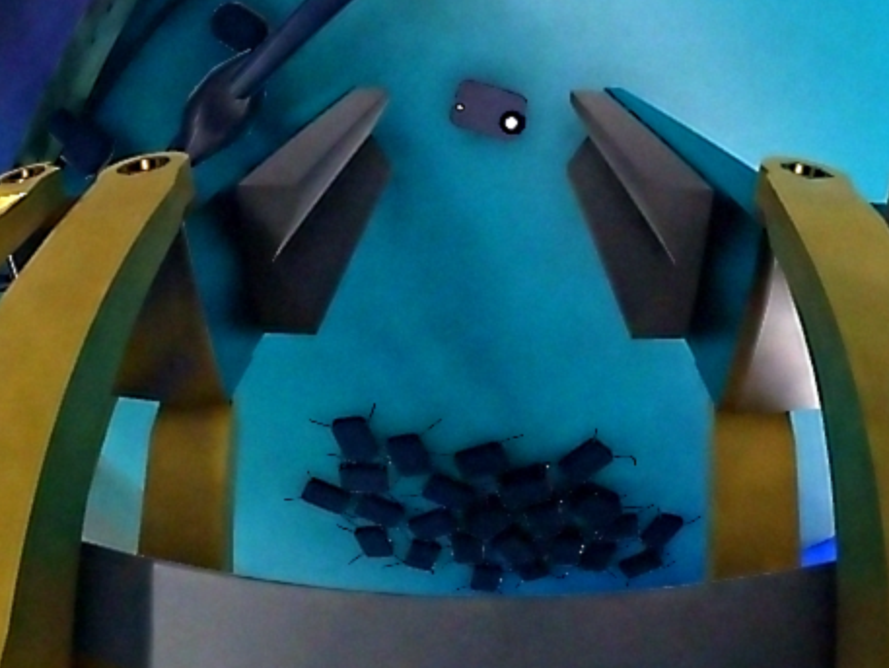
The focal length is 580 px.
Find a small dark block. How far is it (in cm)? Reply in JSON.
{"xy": [491, 113], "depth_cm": 14.5}
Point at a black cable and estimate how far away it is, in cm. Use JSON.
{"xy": [207, 133], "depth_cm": 11.7}
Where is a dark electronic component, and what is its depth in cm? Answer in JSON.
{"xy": [355, 431], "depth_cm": 19.3}
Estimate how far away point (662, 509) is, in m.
0.216
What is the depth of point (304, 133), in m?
0.085
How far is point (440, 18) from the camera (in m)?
0.139
